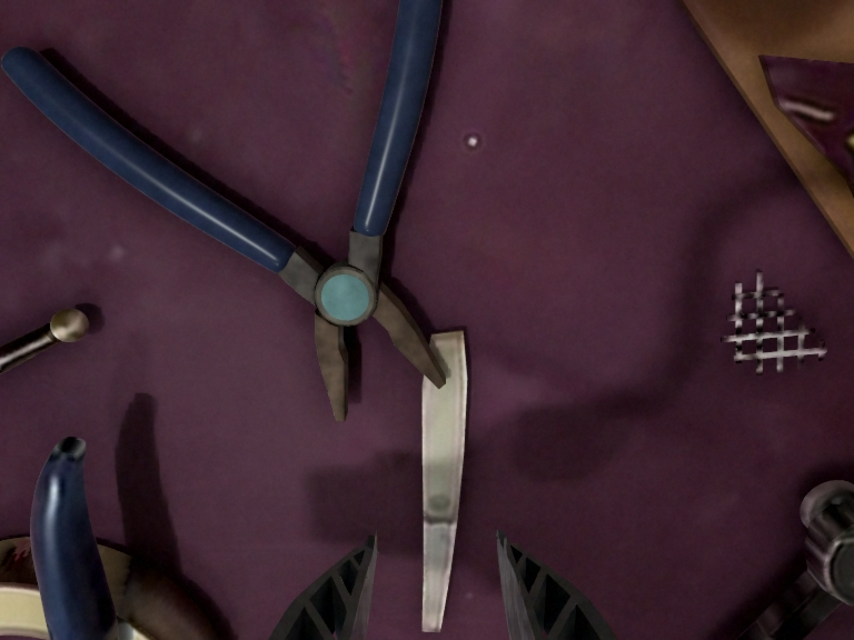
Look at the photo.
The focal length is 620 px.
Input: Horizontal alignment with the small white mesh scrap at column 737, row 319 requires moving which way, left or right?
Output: right
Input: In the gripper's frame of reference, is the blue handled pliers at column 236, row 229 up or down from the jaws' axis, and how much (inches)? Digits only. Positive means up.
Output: 3.2
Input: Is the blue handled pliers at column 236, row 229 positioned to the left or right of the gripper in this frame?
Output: left
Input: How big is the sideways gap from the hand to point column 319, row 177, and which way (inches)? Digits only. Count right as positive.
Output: -1.3
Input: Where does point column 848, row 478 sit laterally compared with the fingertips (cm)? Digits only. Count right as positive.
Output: 13.2
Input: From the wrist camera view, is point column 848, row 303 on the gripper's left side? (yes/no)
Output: no
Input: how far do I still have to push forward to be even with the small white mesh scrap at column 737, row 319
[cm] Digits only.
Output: 1.6
